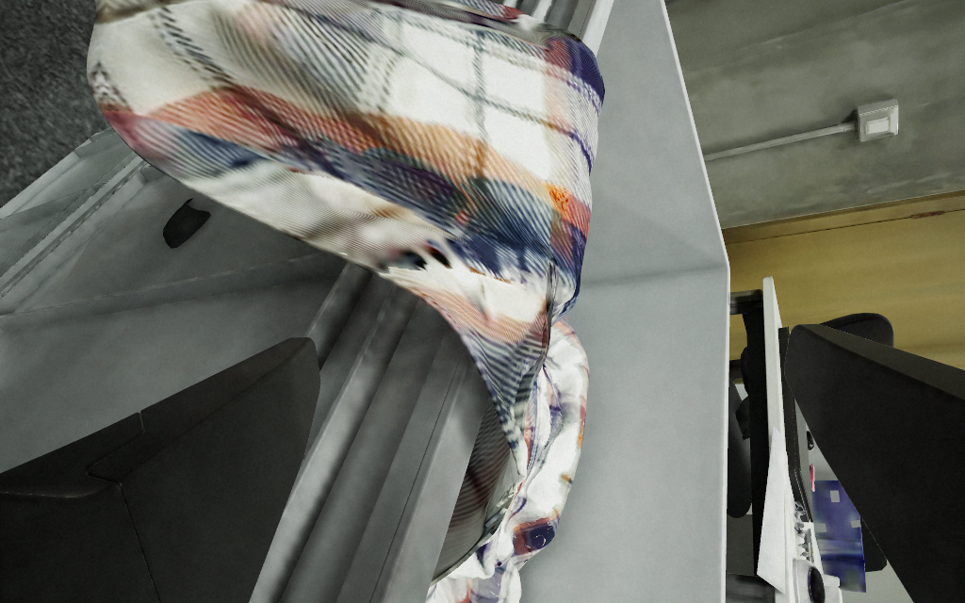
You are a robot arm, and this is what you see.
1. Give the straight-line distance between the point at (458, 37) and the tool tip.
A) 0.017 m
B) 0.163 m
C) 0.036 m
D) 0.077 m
B)
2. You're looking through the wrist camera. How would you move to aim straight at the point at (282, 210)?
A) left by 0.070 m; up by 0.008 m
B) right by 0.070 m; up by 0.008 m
A)
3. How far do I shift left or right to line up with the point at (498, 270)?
Left by 0.008 m
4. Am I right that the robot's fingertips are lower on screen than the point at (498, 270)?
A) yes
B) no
A)
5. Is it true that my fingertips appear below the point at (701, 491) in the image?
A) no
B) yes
A)
